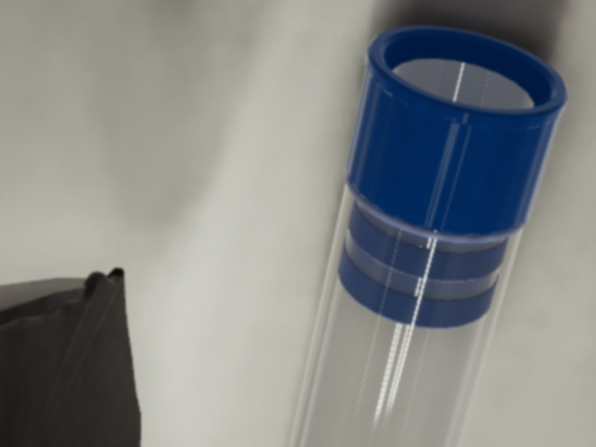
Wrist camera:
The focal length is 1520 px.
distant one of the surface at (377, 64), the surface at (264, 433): The surface at (264, 433)
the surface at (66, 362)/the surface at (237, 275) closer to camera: The surface at (66, 362)
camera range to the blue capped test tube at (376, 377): 9.9cm
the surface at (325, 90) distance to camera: 10.3cm
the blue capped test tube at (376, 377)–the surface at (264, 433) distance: 2.0cm
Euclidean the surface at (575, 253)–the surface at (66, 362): 4.3cm
